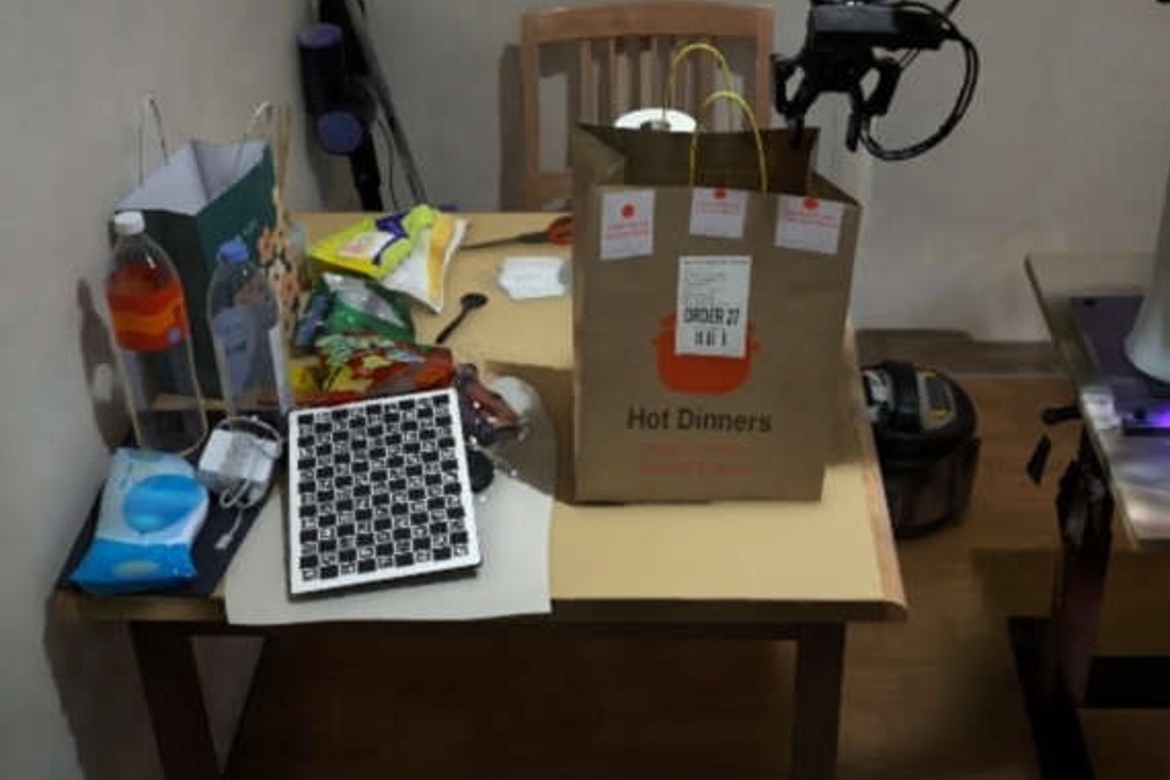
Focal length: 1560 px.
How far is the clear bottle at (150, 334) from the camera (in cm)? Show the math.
True size ~ 8.2 cm
Endpoints: (115, 341), (188, 327)
Size in pixels = sqrt((188 - 115)**2 + (341 - 327)**2) = 74 px
Distance = focal length * true size / size in pixels = 1560 * 8.2 / 74 = 172.9 cm
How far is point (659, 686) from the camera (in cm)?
261.1
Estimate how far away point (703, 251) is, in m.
1.679
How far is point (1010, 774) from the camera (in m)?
2.444
